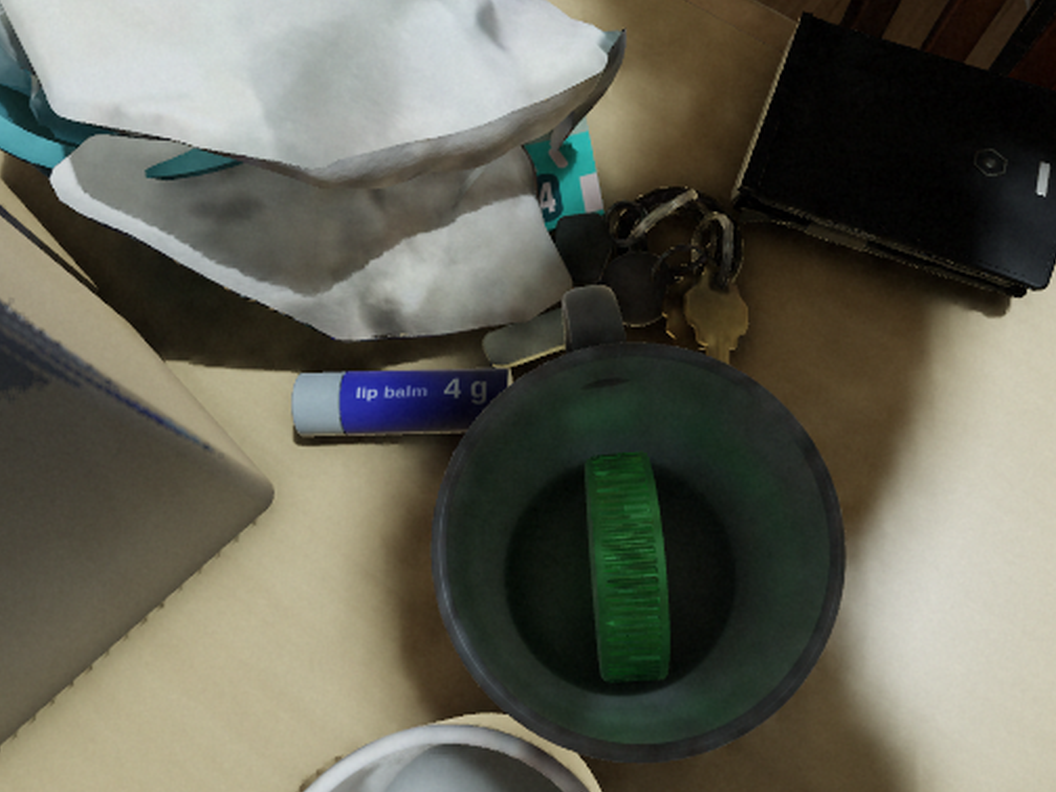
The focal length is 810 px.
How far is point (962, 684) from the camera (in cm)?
24.8
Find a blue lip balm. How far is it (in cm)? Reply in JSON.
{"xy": [432, 394], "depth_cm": 25.2}
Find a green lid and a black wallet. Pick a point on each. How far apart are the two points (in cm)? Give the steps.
Green lid: pixel (617, 629), depth ≈ 19.4 cm
Black wallet: pixel (893, 154), depth ≈ 28.3 cm
Offset in the image plane ≈ 16.8 cm
Depth offset = 28.3 − 19.4 = 8.9 cm
Total distance = √(offset in the image plane² + depth offset²) = √(16.8² + 8.9²) = 19.0 cm
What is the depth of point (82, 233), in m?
0.291
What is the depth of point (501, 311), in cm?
26.5
